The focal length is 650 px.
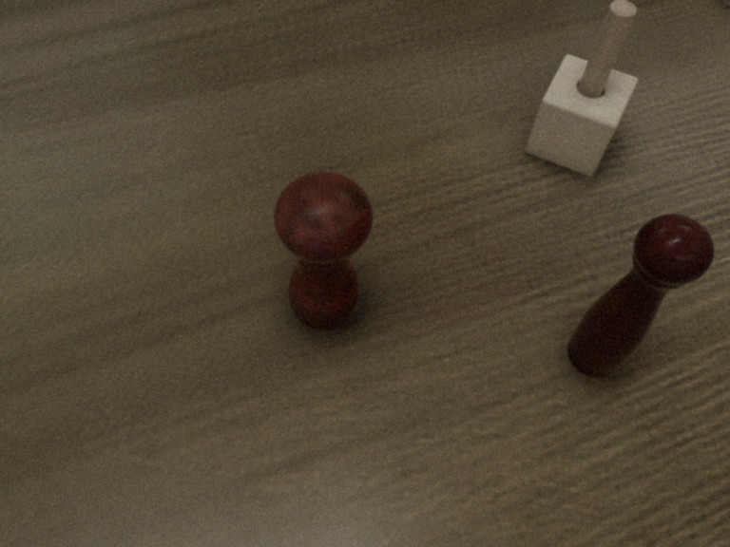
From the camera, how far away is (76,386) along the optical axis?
20.5 cm

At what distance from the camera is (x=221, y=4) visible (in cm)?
30.9

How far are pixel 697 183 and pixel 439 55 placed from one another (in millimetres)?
122

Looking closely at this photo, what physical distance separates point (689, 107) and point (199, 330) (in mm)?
224

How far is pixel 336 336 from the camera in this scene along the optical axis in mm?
218

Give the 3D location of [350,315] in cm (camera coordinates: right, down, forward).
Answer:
(-0.5, 1.4, 21.7)

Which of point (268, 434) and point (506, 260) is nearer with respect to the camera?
point (268, 434)

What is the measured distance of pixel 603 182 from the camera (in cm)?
25.7

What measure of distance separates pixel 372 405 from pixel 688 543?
0.099 meters

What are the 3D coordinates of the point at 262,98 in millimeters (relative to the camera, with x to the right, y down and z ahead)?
(-43, -74, 276)

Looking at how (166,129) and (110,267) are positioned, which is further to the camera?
(166,129)

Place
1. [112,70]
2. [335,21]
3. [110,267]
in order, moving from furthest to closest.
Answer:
[335,21], [112,70], [110,267]

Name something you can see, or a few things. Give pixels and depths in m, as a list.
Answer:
- light wooden block [585, 134]: 0.243 m
- dark red wooden peg [668, 250]: 0.155 m
- wooden dowel [597, 79]: 0.235 m

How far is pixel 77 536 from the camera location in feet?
0.597

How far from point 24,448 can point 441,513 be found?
0.410 ft

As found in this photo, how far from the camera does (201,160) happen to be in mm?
257

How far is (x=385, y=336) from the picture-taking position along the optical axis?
218 mm

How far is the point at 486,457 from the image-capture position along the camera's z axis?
0.197m
